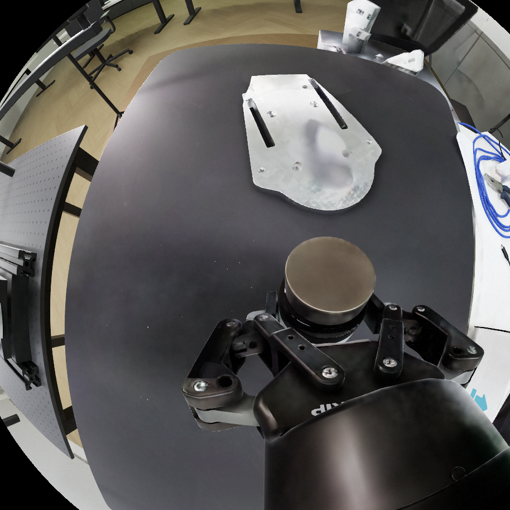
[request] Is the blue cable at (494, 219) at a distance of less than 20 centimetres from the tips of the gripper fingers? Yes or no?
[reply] no
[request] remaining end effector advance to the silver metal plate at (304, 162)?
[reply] 12.7 centimetres
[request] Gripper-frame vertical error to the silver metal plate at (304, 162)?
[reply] 12.5 centimetres up
